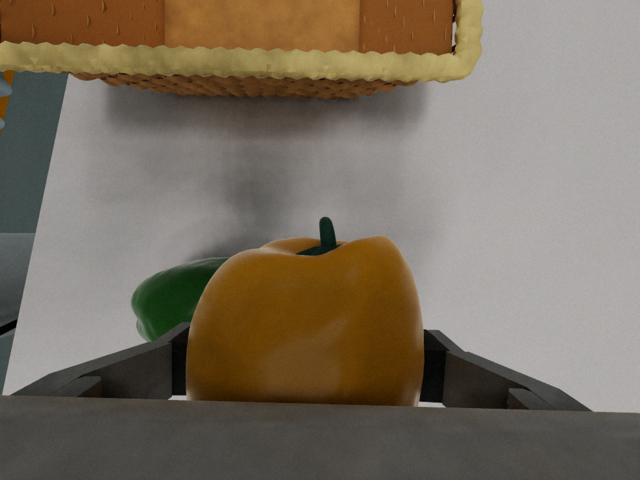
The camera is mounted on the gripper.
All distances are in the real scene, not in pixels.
> Straight-line distance, point [174, 400] to point [587, 56]?
17.1 in.
> how far away is point [286, 166] from the camera in this shot
8.9 in.
> So how far away from us is point [40, 190] in this picture?
37.8 in.
> Seen from the camera, which is farther off, point [589, 340] or point [174, 400]?
Point [589, 340].
> Could you estimate how far point [124, 450] is from the camera?
1.0 in.
> Point [587, 56] is less than 5 in from camera, true?
No.
> Can you tell how far point [32, 319] is from the camera?
8.9 in.
